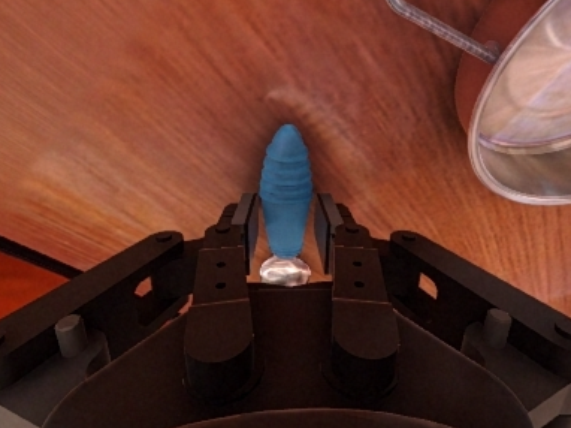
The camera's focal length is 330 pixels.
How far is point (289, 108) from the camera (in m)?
0.131
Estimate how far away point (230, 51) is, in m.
0.115
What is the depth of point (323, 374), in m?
0.060
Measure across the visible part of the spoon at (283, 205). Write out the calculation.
Actual span ~ 2.1 cm
Endpoints: (263, 205), (309, 205)
Apparent span = 309 - 263 = 46 px
